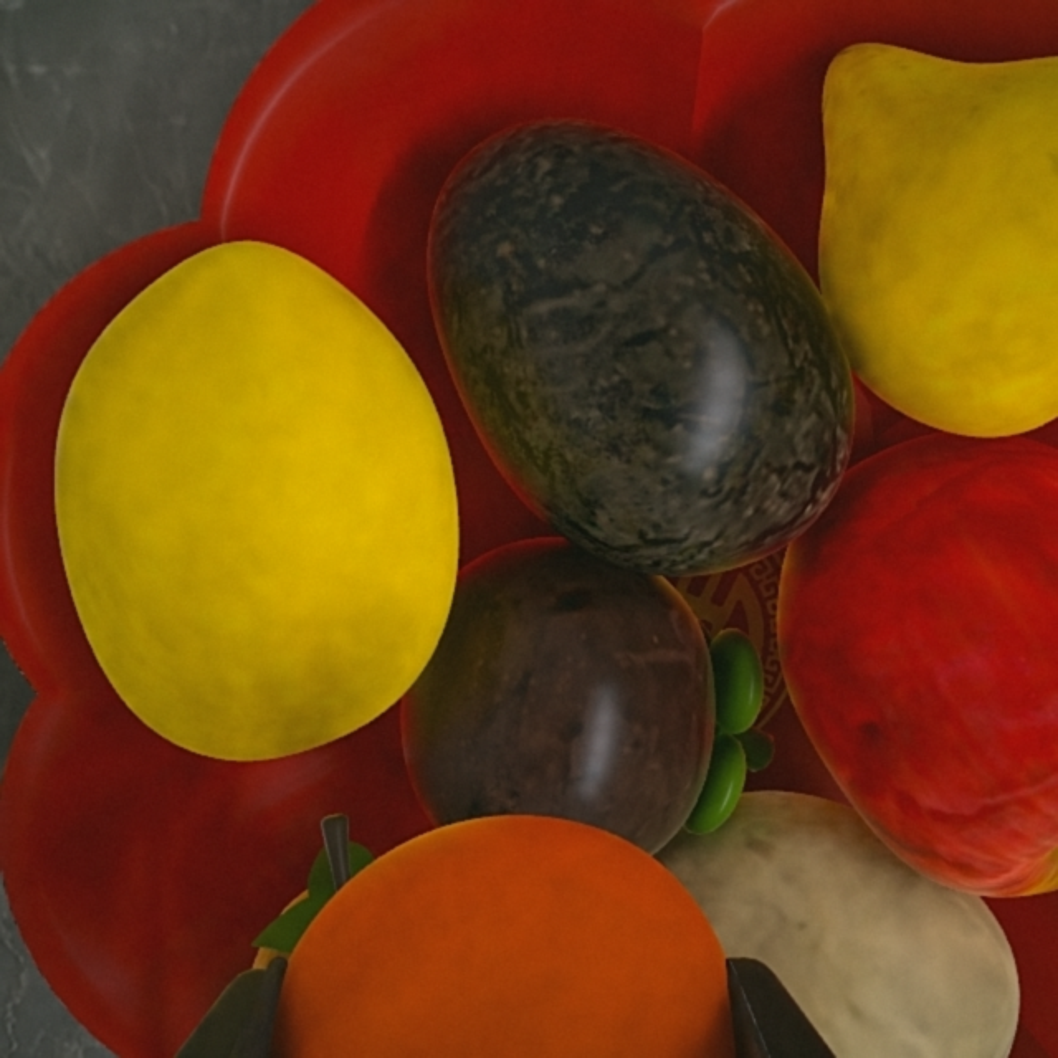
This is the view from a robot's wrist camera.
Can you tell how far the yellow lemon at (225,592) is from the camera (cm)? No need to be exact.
13 centimetres
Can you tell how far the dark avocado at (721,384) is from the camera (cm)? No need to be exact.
14 centimetres
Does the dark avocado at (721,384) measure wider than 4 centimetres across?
yes
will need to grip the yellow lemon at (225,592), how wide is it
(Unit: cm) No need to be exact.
6 centimetres
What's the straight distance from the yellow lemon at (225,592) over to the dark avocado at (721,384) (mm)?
75 millimetres
